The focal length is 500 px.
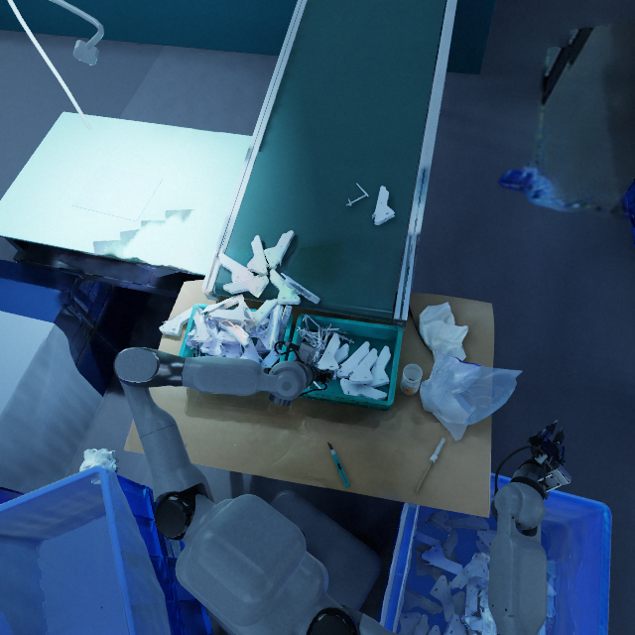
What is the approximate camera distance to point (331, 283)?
5.412 ft

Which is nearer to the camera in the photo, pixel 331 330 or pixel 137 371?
pixel 137 371

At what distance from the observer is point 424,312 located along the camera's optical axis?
1.680 meters

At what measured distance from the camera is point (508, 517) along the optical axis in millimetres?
1042

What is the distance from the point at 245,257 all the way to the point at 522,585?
48.23 inches

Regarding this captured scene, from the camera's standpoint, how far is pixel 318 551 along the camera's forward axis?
185.7 cm

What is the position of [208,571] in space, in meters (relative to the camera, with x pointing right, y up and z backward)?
(-0.156, -0.364, -0.721)

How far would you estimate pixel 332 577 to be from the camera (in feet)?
5.945

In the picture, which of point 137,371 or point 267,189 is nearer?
point 137,371

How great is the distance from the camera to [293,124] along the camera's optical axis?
1940 mm

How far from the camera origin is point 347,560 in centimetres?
183.5

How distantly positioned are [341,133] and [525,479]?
136.9 centimetres

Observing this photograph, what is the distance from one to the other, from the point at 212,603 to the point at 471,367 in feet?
3.306

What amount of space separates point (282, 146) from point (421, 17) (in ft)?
2.831

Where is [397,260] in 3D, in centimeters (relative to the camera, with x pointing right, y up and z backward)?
(26.4, 18.9, -166.0)

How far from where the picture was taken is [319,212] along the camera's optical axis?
176.5cm

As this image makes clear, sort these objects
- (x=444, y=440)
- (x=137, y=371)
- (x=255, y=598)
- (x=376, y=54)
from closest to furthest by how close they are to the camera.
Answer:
1. (x=255, y=598)
2. (x=137, y=371)
3. (x=444, y=440)
4. (x=376, y=54)

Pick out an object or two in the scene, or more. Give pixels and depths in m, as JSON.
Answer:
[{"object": "brackets", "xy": [452, 611], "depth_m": 1.594}, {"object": "green conveyor belt", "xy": [369, 122], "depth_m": 1.908}, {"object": "green crate", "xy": [362, 330], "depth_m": 1.644}, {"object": "translucent plastic bag", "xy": [449, 373], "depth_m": 1.476}, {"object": "loose white bracket", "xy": [252, 283], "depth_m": 1.653}, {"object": "clear jar", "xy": [408, 386], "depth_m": 1.508}]
